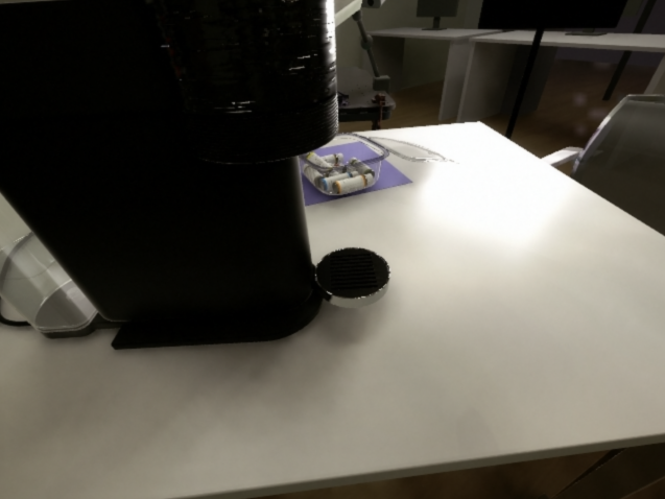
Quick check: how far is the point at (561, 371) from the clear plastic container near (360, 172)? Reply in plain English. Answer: Measured point to point, the point at (561, 371) and the clear plastic container near (360, 172) are 40.4 cm apart.
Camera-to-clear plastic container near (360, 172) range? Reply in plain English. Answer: The photo places the clear plastic container near (360, 172) at a depth of 55.7 cm.
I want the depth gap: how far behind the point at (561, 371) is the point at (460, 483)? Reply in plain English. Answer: From the viewpoint, the point at (460, 483) is farther than the point at (561, 371) by approximately 53.0 cm.
